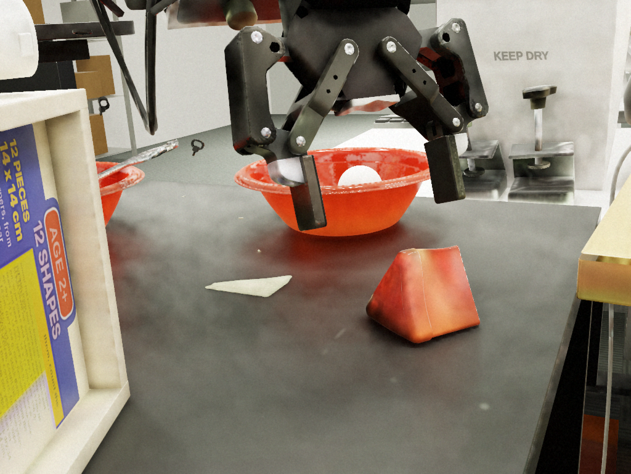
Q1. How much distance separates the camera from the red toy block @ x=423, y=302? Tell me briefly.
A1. Close to 335 mm.

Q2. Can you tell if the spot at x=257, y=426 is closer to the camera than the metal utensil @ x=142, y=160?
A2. Yes.

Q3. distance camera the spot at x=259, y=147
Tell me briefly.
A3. Approximately 323 mm.

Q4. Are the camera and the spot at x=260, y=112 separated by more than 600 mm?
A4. No.

